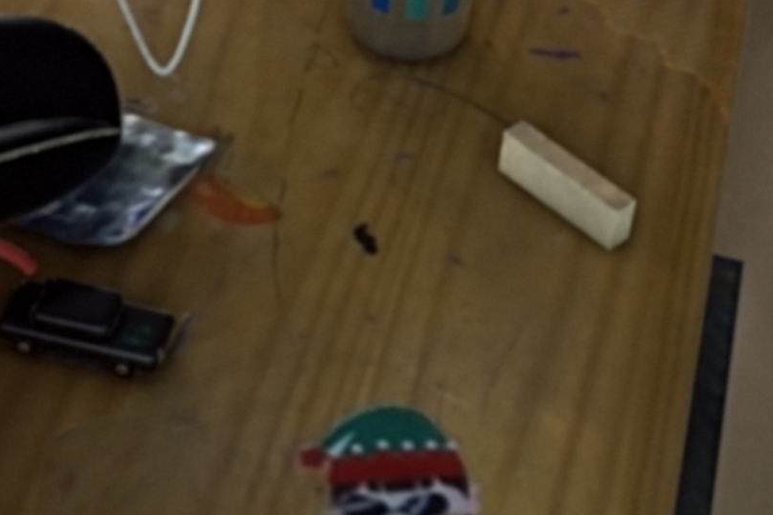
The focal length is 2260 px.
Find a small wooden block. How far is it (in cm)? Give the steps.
Pixel: (533, 152)
Edges: (503, 138), (629, 230)
Span in the image = √((629 - 503)² + (230 - 138)²) = 156 px
Real span ≈ 7.8 cm
Depth = focal length × real span / span in the image = 2260 × 7.8 / 156 = 113.0 cm
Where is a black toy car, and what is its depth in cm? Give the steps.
Pixel: (75, 335)
Edges: (1, 307), (169, 346)
Span in the image = √((169 - 1)² + (346 - 307)²) = 172 px
Real span ≈ 7.4 cm
Depth = focal length × real span / span in the image = 2260 × 7.4 / 172 = 97.2 cm
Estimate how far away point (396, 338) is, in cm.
102.0
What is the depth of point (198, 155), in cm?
106.1
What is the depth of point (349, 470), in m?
0.956
